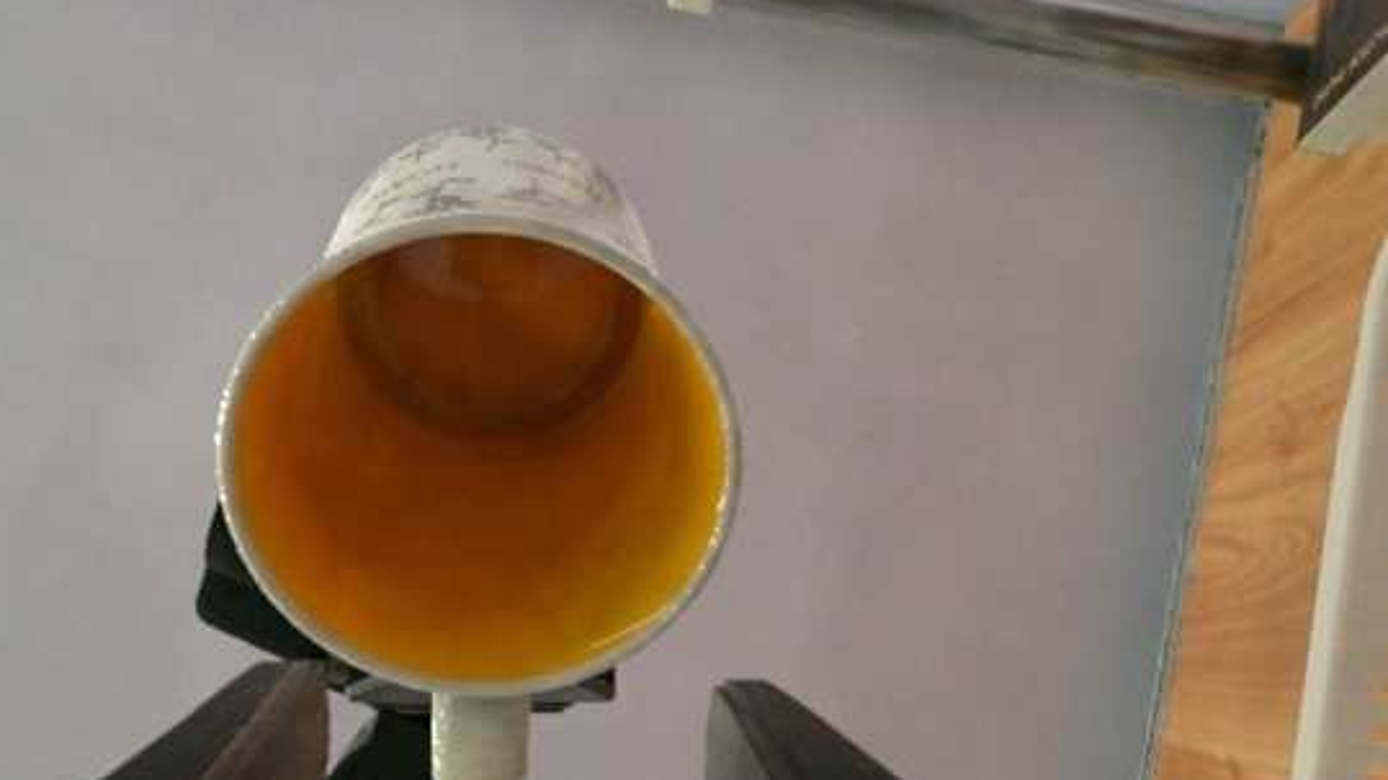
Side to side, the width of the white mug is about 8.7 centimeters.
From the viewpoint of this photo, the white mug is 35.5 centimeters away.
